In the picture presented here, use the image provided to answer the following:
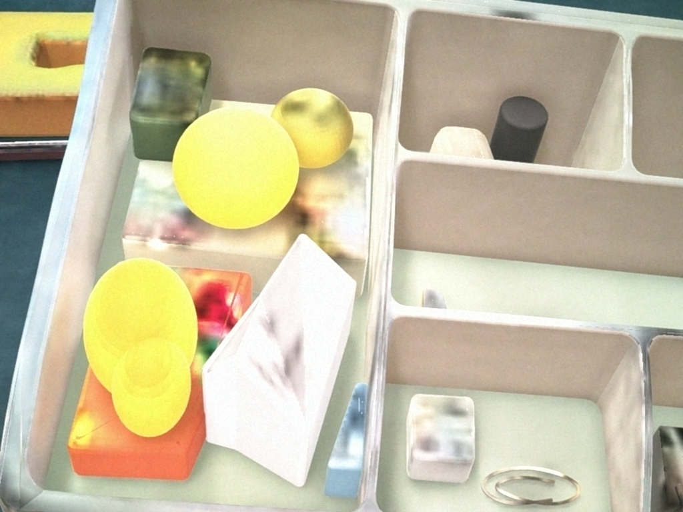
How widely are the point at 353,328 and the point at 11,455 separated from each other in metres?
0.101

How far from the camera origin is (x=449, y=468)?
26.1 cm

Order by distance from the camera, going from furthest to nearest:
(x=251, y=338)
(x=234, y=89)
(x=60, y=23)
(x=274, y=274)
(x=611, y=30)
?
(x=60, y=23) → (x=234, y=89) → (x=611, y=30) → (x=274, y=274) → (x=251, y=338)

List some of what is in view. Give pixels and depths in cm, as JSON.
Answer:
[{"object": "white die", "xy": [431, 431], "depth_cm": 26.3}, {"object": "yellow toy fruit", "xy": [231, 192], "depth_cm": 26.9}, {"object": "white packet", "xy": [285, 356], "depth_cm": 25.8}, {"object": "paper clip", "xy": [549, 503], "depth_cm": 26.5}]

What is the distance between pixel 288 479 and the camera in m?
0.264

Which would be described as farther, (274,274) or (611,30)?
(611,30)

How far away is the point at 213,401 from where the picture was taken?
253 mm

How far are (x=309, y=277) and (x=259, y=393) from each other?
38 millimetres

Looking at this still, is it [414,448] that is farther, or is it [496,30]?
[496,30]

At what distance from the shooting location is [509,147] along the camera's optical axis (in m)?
0.320

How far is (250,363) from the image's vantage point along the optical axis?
241mm

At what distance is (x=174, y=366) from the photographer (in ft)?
0.775

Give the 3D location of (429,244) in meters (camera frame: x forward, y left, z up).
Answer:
(0.314, -0.026, 0.003)

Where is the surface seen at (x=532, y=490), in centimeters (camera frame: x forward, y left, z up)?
(26.9, -4.9, -6.0)

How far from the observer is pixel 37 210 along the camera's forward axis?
0.558 metres

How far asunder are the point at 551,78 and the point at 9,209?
0.338m

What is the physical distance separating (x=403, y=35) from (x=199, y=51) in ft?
0.208

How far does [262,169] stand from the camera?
27.0cm
